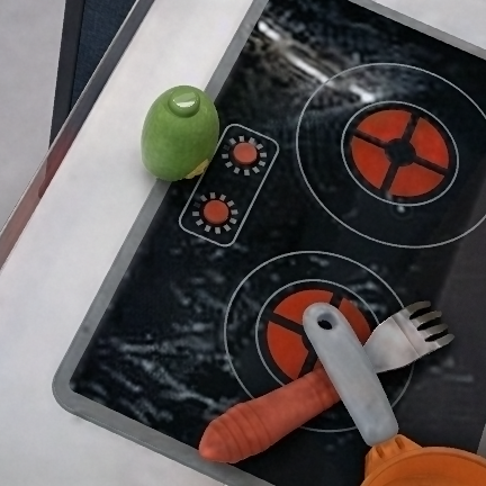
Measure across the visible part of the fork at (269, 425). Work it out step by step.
Physical size ≈ 2.1 cm
Edge pixels: (256, 398), (277, 440)
Apparent size = √((277 − 256)² + (440 − 398)²) = 47 px
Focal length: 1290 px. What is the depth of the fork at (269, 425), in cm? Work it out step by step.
Distance from the camera = focal length × physical size ÷ apparent size = 1290 × 2.1 ÷ 47 = 57.6 cm
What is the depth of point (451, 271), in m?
0.62
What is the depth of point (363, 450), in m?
0.57
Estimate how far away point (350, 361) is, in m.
0.55
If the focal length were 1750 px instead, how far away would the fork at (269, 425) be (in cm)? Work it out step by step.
Distance from the camera = focal length × physical size ÷ apparent size = 1750 × 2.1 ÷ 47 = 78.2 cm
